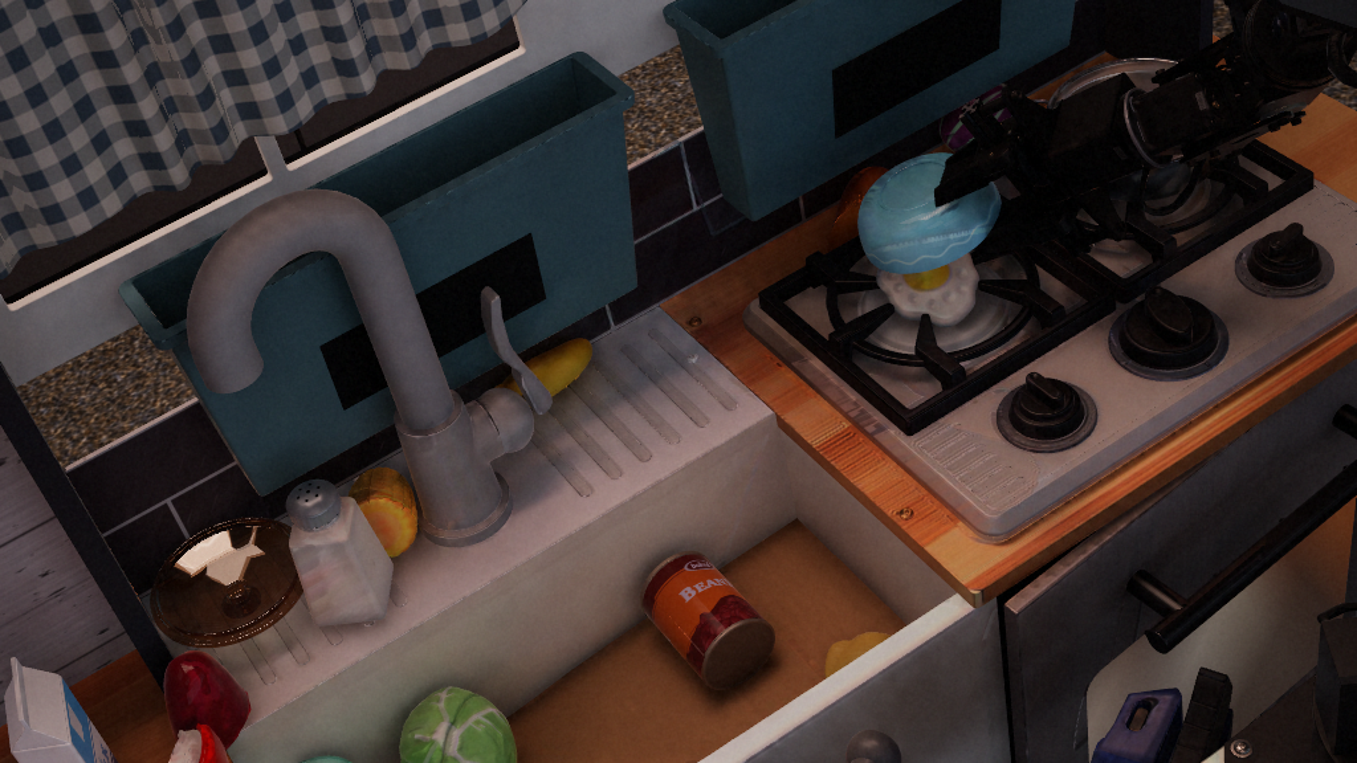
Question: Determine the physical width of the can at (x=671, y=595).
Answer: Just about 43 millimetres.

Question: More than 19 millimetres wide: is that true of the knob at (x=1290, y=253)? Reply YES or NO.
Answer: YES.

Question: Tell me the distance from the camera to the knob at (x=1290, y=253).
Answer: Close to 946 millimetres.

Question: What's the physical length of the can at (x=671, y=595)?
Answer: Approximately 74 millimetres.

